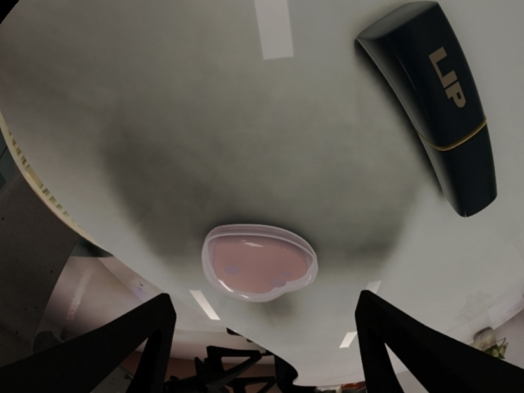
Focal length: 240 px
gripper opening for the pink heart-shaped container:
5.0cm.
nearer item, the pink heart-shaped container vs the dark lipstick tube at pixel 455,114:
The dark lipstick tube.
